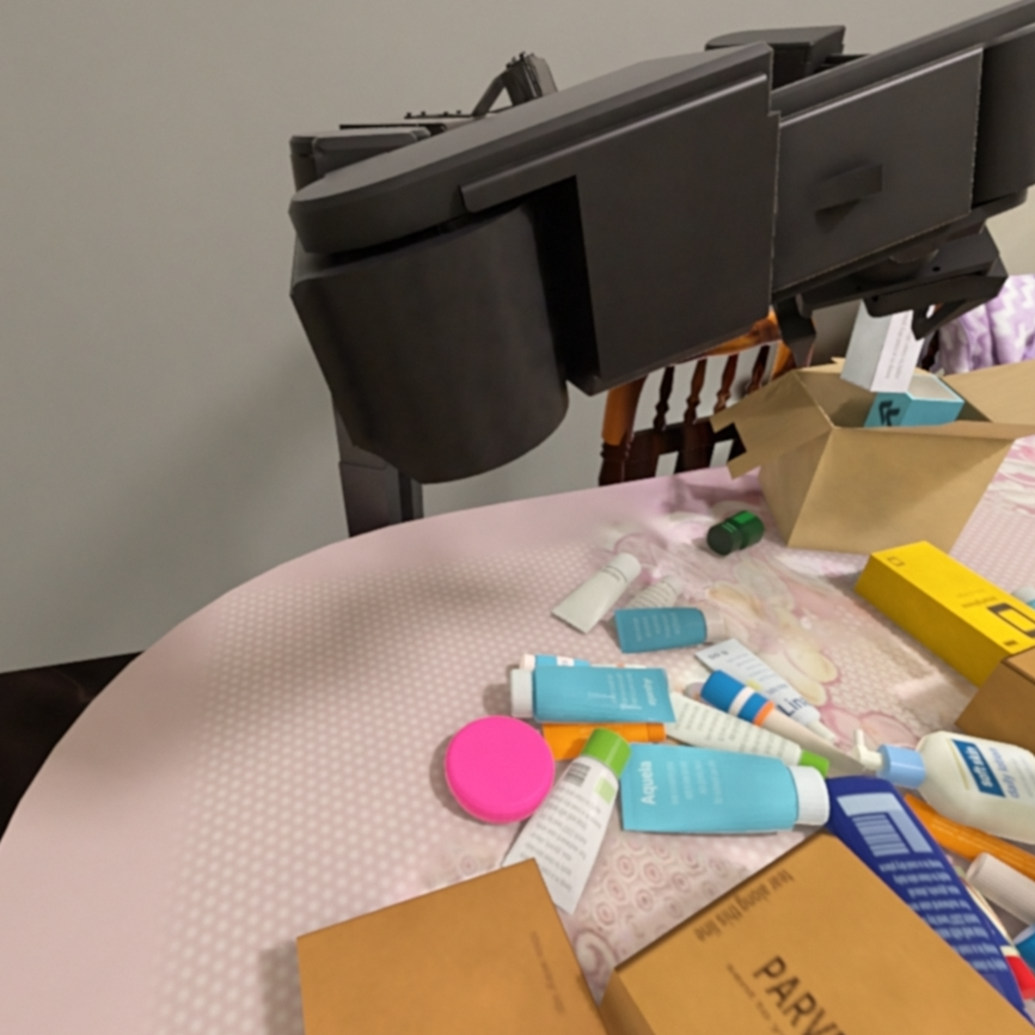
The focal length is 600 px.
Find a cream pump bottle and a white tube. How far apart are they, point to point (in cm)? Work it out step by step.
Cream pump bottle: pixel (985, 795), depth ~ 50.8 cm
White tube: pixel (570, 858), depth ~ 50.1 cm
Gap across the image ~ 35.4 cm
Depth gap = 50.8 - 50.1 = 0.7 cm
Straight-line distance = sqrt(gap across the image**2 + depth gap**2) = sqrt(35.4**2 + 0.7**2) = 35.4 cm
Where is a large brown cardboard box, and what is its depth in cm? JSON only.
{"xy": [830, 500], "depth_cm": 80.0}
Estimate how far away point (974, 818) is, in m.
0.507
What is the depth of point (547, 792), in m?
0.544
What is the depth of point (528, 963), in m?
0.408
